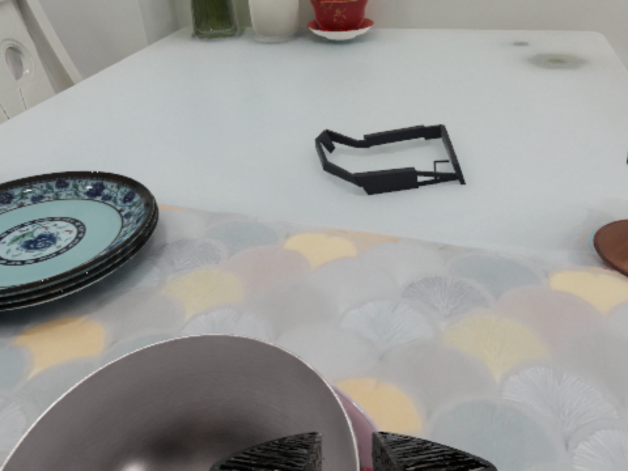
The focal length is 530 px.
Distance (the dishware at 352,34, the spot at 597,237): 63 centimeters.
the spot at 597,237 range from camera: 40 centimeters.
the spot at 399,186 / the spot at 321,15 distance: 54 centimeters.
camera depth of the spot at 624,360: 31 centimeters.
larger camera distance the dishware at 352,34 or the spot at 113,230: The dishware at 352,34.
